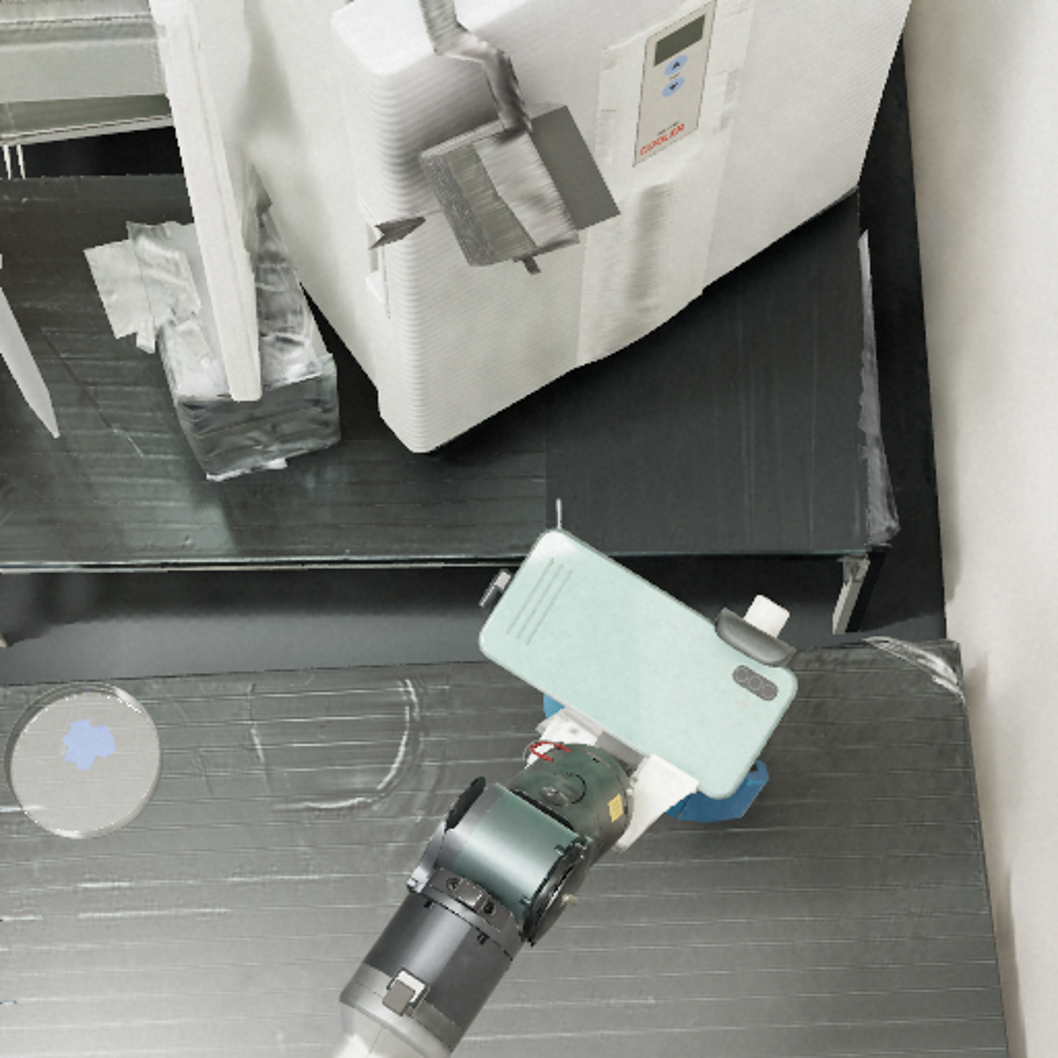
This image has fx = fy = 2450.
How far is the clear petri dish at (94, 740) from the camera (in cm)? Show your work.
Real size ≈ 9.2 cm
Opposite edges: (27, 815), (140, 702)
Size in pixels = sqrt((140 - 27)^2 + (815 - 702)^2) = 160 px
Distance = focal length * real size / size in pixels = 2450 * 9.2 / 160 = 140.9 cm
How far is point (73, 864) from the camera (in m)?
1.415
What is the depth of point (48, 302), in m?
1.549
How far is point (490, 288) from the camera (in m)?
1.314
